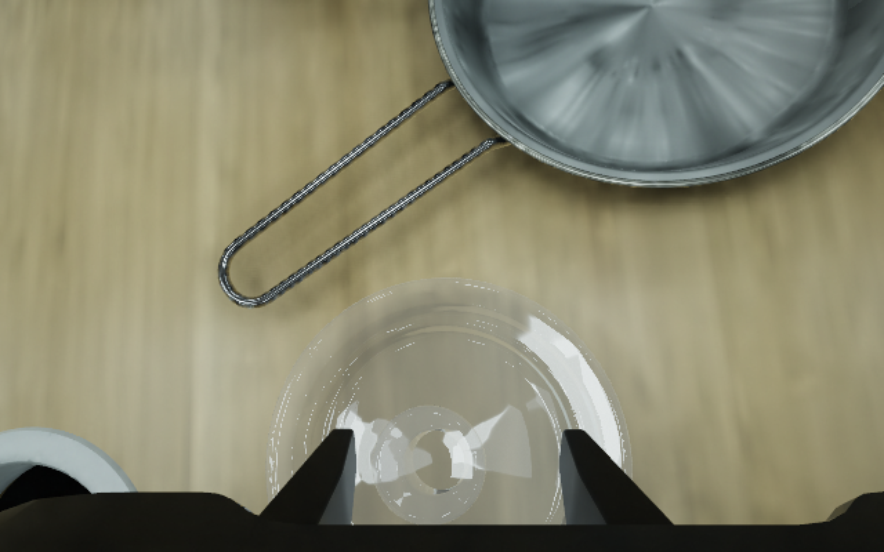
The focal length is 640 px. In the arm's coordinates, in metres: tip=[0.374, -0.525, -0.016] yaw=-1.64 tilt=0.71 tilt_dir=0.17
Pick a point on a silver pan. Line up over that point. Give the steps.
Silver pan: at (619, 126)
Where the gripper would land: (467, 444)
Error right in the image ≈ 0.039 m
Error up in the image ≈ 0.086 m
Image right, in the arm's axes = (cos(yaw), sin(yaw)) = (cos(-1.64), sin(-1.64)) = (-0.069, -0.998)
Image up, in the arm's axes = (-sin(yaw), cos(yaw)) = (0.998, -0.069)
Move = error right · image right + error up · image up = 0.039 · (-0.069, -0.998) + 0.086 · (0.998, -0.069) = (0.083, -0.045) m
Target = tip + move = (0.374, -0.525) + (0.083, -0.045) = (0.457, -0.570) m
Length of the move = √(0.083² + (-0.045)²) = 0.094 m
Lined up before moving (within 0.02 m)? 0.094 ≥ 0.02, so no
